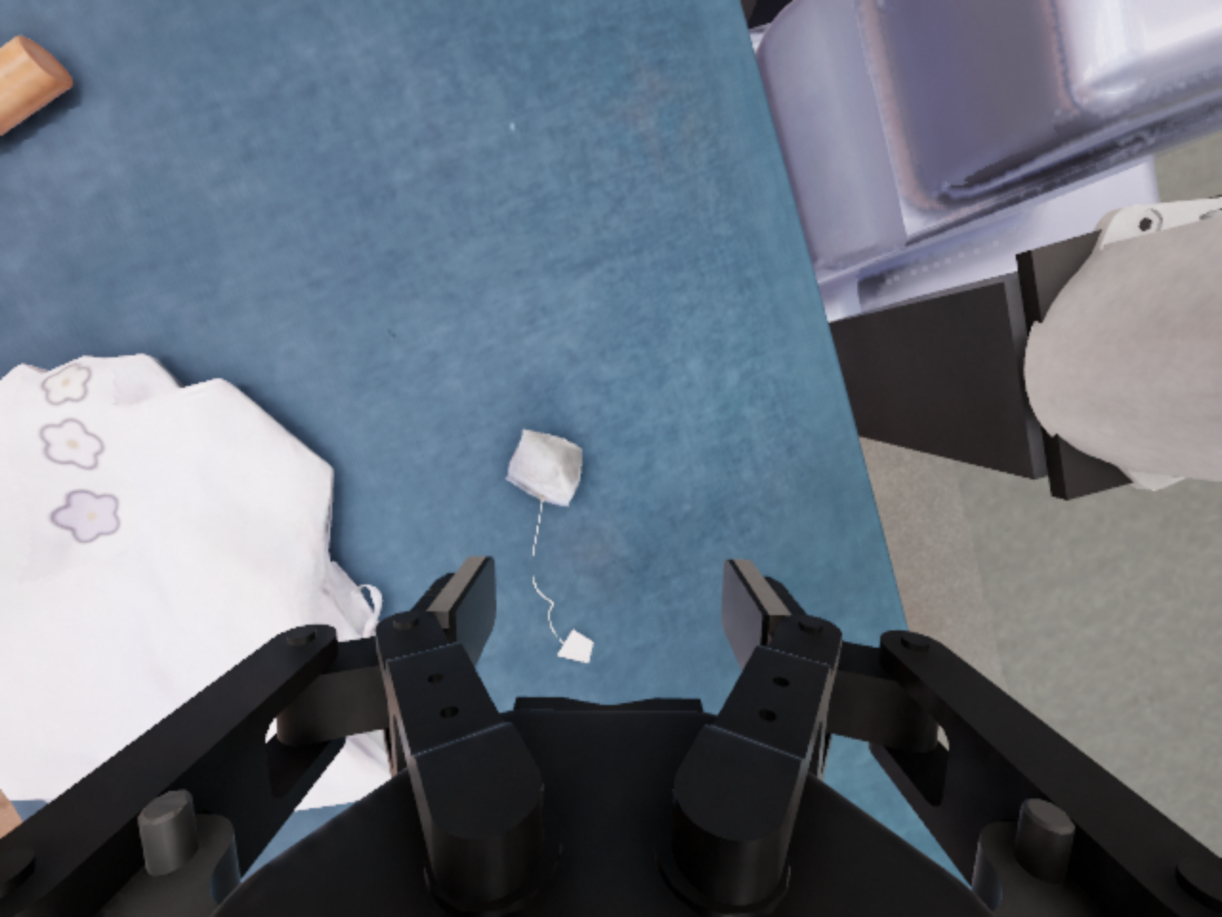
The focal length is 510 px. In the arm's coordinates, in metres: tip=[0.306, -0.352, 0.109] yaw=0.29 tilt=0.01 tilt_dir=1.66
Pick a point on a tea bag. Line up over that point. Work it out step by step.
Tea bag: pixel (533, 467)
Where the gripper would land: (609, 465)
Offset right in the image ≈ -0.048 m
Offset up in the image ≈ 0.004 m
Image right, in the arm's axes = (cos(yaw), sin(yaw)) = (cos(0.29), sin(0.29)) = (0.958, 0.286)
Image up, in the arm's axes = (-sin(yaw), cos(yaw)) = (-0.286, 0.958)
Move = offset right × image right + offset up × image up = -0.048 × (0.958, 0.286) + 0.004 × (-0.286, 0.958) = (-0.047, -0.010) m
Target = tip + move = (0.306, -0.352) + (-0.047, -0.010) = (0.259, -0.362) m
Distance to move = √((-0.047)² + (-0.010)²) = 0.048 m
Lined up already (within 0.02 m)? 0.048 ≥ 0.02, so no
